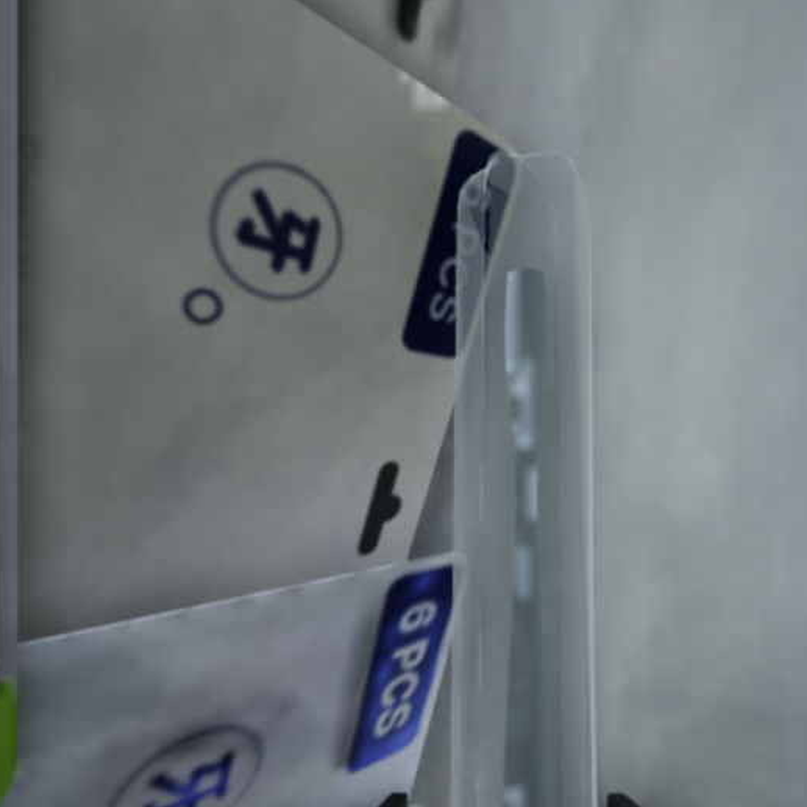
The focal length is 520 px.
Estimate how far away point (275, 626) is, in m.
0.083
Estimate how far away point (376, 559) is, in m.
0.133
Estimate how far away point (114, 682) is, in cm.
6.9
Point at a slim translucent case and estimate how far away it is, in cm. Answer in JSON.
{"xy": [547, 667], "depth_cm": 8.5}
